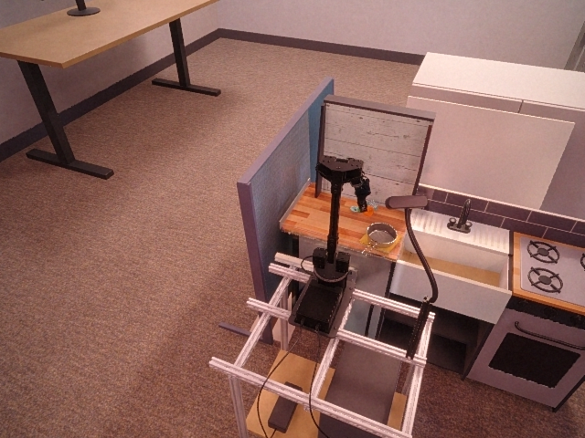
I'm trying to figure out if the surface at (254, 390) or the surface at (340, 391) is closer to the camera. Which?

surface at (340, 391)

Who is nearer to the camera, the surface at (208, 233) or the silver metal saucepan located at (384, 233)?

silver metal saucepan located at (384, 233)

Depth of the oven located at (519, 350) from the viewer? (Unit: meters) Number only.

1.32

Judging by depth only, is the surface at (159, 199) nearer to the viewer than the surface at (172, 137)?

Yes

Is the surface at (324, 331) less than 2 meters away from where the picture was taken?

Yes

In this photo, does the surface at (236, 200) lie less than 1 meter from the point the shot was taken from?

No

